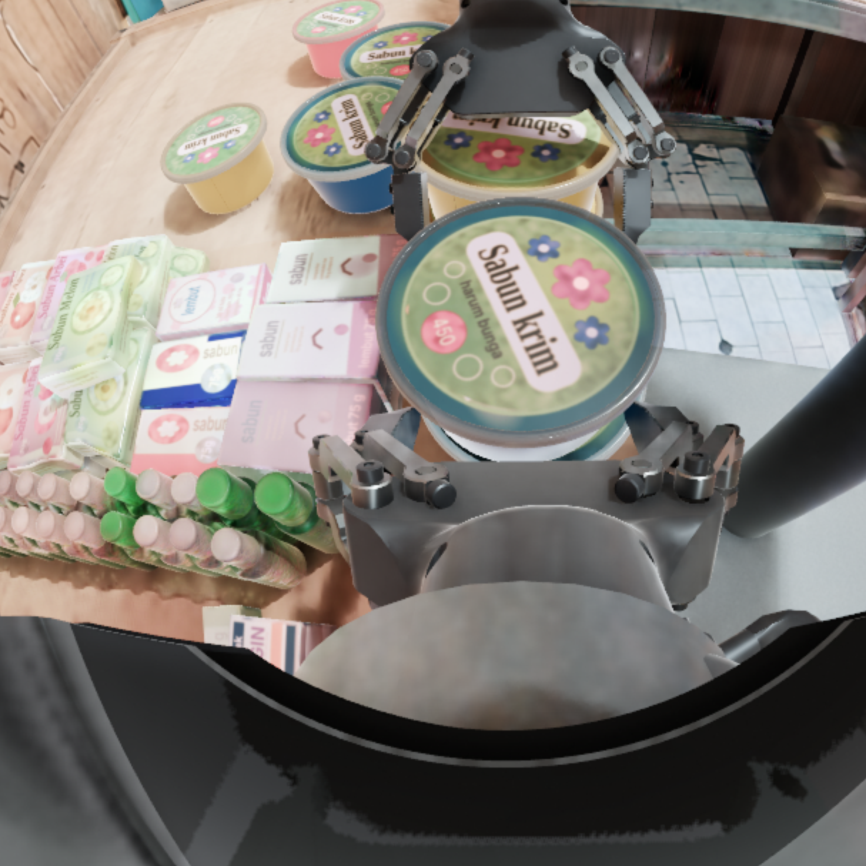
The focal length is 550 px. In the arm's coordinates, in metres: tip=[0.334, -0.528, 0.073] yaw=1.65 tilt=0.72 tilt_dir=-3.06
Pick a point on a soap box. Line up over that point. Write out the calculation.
Soap box: pixel (271, 348)
Going straight down, the gripper lands at: (521, 422)
Offset right in the image ≈ -0.132 m
Offset up in the image ≈ 0.045 m
Image right, in the arm's axes = (cos(yaw), sin(yaw)) = (cos(1.65), sin(1.65)) = (-0.079, 0.997)
Image up, in the arm's axes = (-sin(yaw), cos(yaw)) = (-0.997, -0.079)
Move = offset right · image right + offset up · image up = -0.132 · (-0.079, 0.997) + 0.045 · (-0.997, -0.079) = (-0.034, -0.135) m
New position = tip + move = (0.334, -0.528) + (-0.034, -0.135) = (0.300, -0.663) m
Length of the move = √((-0.034)² + (-0.135)²) = 0.139 m
Lined up to begin with (within 0.02 m)? 0.139 ≥ 0.02, so no
